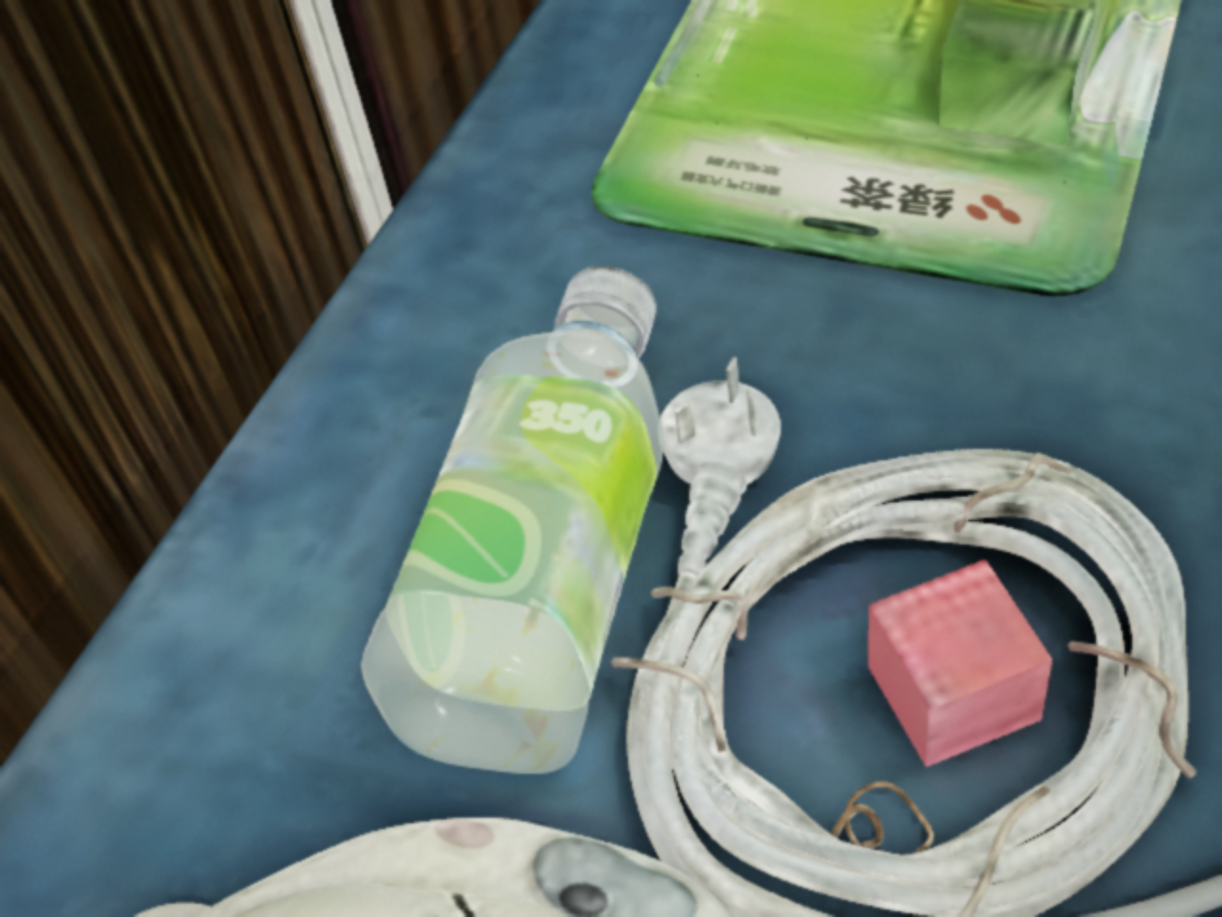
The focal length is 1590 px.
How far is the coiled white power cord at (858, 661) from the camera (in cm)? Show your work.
True size: about 14.5 cm
Edges: (662, 622), (1187, 728)
Size in the image = sqrt((1187 - 662)^2 + (728 - 622)^2) = 536 px
Distance from the camera = focal length * true size / size in the image = 1590 * 14.5 / 536 = 43.0 cm
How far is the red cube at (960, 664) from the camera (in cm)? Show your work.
True size: about 4.6 cm
Edges: (927, 583), (991, 739)
Size in the image = sqrt((991 - 927)^2 + (739 - 583)^2) = 169 px
Distance from the camera = focal length * true size / size in the image = 1590 * 4.6 / 169 = 43.3 cm
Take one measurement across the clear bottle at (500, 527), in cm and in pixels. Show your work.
True size: about 6.2 cm
Edges: (426, 506), (628, 565)
Size in the image = sqrt((628 - 426)^2 + (565 - 506)^2) = 210 px
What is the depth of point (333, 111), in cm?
100.4
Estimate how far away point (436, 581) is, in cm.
42.8
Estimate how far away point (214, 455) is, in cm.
103.2
